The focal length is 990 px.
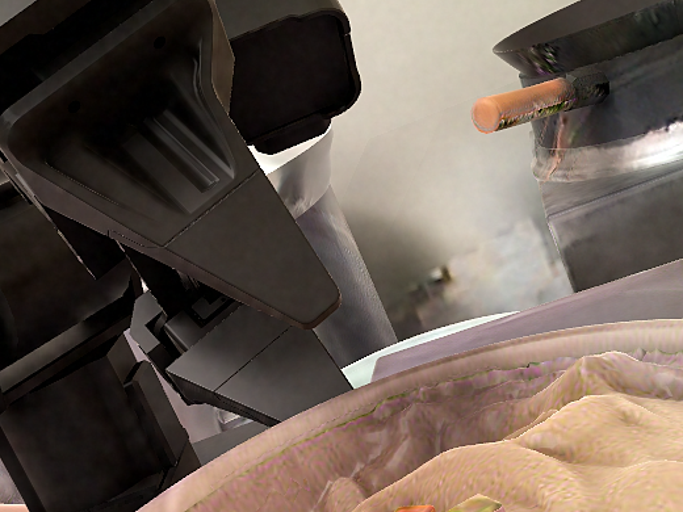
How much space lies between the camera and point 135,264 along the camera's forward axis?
0.981 ft

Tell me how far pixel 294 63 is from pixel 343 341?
0.944m

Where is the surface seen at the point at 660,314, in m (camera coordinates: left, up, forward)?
(-0.132, -0.024, 0.415)

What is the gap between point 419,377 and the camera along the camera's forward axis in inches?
10.17

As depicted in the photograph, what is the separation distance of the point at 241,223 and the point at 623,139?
94.9 cm

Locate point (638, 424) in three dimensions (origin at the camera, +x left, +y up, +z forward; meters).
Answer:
(-0.058, -0.033, 0.194)

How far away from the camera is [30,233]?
36.4 centimetres

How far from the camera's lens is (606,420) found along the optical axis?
0.195 metres

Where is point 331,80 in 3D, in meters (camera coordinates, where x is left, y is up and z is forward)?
(0.003, 0.055, 0.316)

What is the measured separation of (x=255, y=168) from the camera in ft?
0.721

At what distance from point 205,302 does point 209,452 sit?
16.6 centimetres

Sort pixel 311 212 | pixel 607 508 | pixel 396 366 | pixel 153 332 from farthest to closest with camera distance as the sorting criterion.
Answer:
pixel 311 212
pixel 396 366
pixel 153 332
pixel 607 508

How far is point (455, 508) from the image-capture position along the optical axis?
0.173m

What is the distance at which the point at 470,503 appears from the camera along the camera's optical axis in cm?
17.3

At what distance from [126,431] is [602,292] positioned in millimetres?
226

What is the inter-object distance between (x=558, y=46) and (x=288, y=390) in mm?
877

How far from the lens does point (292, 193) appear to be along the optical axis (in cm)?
118.5

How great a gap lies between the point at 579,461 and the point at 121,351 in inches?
10.28

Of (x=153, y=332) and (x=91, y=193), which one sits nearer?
(x=91, y=193)

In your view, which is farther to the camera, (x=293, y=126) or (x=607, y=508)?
(x=293, y=126)

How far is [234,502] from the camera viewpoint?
0.248m

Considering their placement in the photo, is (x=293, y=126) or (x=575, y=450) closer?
(x=575, y=450)

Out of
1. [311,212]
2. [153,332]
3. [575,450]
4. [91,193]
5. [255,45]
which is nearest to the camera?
[575,450]
